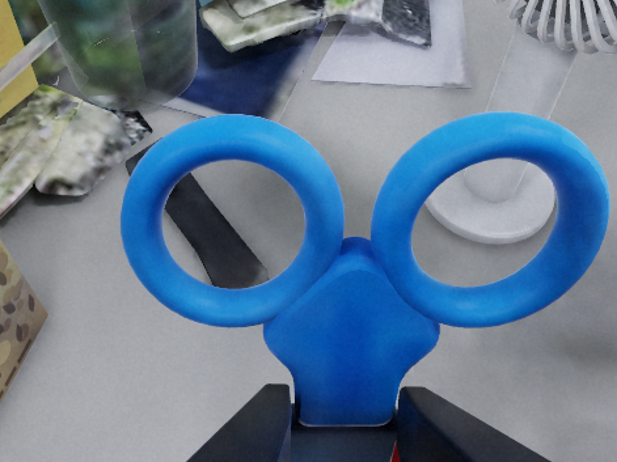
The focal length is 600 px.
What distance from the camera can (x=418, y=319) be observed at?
8.7 cm

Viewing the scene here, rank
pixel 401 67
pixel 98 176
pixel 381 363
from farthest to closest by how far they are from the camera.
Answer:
1. pixel 401 67
2. pixel 98 176
3. pixel 381 363

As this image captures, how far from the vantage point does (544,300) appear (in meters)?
0.085

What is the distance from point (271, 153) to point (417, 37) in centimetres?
37.6

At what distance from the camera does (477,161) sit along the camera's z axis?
7.2cm

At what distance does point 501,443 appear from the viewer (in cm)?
7.8

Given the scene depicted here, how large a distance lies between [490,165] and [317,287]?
250mm

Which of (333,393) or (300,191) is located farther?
(333,393)

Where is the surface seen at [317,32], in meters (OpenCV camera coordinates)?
(0.006, -0.136, 0.422)

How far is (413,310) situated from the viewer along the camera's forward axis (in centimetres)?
8.6

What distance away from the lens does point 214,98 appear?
379mm

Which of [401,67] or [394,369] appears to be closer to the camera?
[394,369]

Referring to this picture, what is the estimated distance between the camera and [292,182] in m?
0.074

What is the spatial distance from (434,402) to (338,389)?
15 millimetres

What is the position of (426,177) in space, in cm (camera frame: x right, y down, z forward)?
(1.4, -0.6, 7.3)

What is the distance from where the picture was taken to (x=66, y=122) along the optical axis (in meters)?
0.344

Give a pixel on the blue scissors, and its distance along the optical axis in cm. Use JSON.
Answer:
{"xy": [346, 372], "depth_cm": 9.3}

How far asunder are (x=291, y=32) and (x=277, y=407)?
1.135 feet
